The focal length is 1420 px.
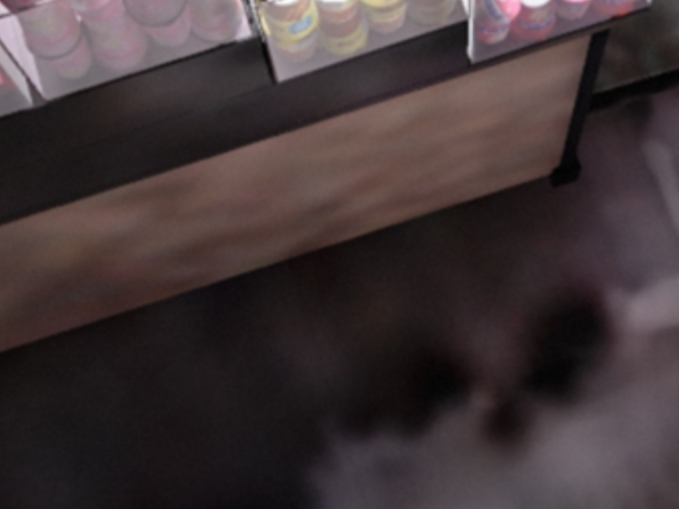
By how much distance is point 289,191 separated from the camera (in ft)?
7.041

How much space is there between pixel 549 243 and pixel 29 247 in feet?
3.084

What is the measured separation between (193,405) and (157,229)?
460mm

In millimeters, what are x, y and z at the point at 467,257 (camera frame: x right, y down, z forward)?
(225, 5, 2505)

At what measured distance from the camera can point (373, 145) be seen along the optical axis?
2068mm

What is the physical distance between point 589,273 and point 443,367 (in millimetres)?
303

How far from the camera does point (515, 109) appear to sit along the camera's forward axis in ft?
6.930

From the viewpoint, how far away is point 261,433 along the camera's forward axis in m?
2.451

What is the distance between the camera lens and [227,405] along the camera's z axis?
2468 millimetres

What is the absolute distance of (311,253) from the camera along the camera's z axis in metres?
2.527

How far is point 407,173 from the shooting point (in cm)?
224.0

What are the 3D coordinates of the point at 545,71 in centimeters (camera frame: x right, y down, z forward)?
(28.8, -25.6, 200.0)

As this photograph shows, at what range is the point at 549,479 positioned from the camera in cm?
239.6

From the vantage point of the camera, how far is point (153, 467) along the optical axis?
2.449 m

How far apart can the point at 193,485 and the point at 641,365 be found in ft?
2.600

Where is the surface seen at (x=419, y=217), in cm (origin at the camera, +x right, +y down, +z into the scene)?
(14.2, -6.6, 253.0)
